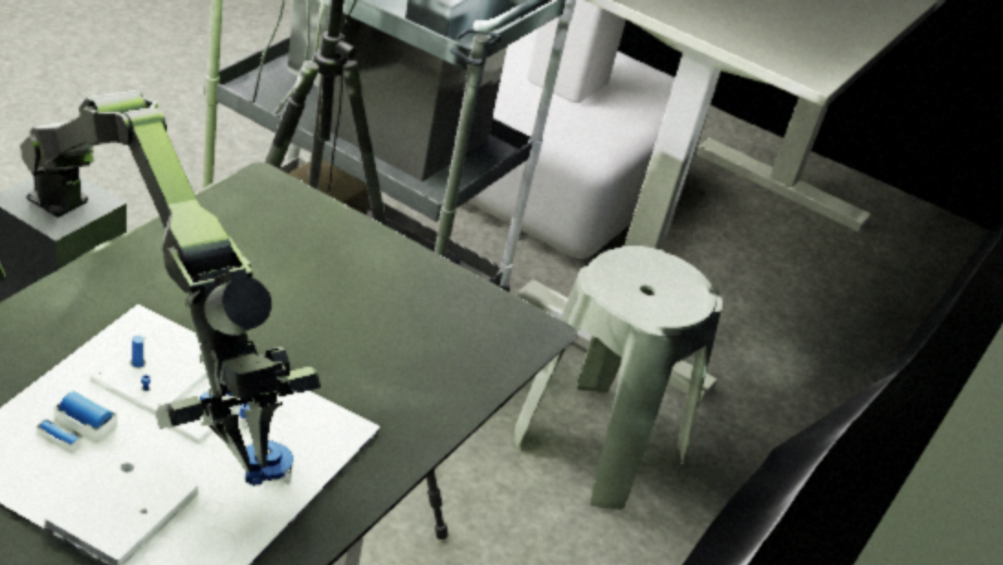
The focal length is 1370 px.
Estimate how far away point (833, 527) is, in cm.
299.5
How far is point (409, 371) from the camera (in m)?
1.841
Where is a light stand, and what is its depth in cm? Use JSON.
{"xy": [338, 57], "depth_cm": 223.8}
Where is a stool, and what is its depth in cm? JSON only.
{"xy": [650, 329], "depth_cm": 266.8}
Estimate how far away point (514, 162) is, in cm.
298.5
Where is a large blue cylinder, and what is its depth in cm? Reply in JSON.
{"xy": [74, 406], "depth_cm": 164.5}
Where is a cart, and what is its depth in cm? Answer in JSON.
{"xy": [468, 55], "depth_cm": 255.9}
